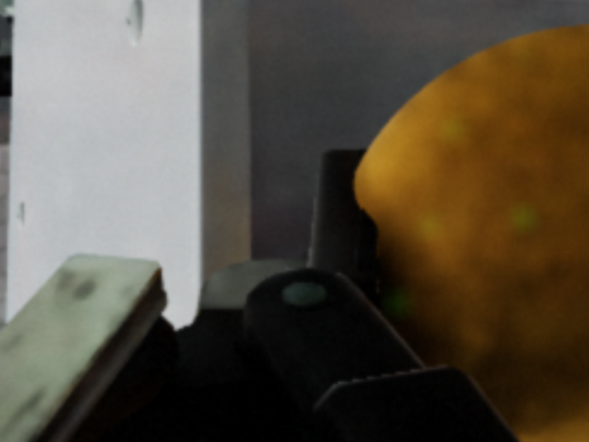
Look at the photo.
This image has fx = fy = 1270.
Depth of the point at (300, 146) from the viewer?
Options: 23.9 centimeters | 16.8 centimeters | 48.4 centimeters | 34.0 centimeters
34.0 centimeters
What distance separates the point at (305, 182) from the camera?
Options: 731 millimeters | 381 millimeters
381 millimeters
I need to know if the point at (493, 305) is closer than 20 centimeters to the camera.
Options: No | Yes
Yes
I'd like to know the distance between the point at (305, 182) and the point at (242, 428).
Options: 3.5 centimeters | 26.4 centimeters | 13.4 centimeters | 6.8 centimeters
26.4 centimeters
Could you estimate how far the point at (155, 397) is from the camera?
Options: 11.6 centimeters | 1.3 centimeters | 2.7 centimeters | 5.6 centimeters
11.6 centimeters
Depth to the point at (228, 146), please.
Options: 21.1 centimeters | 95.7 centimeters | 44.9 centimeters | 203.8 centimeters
21.1 centimeters
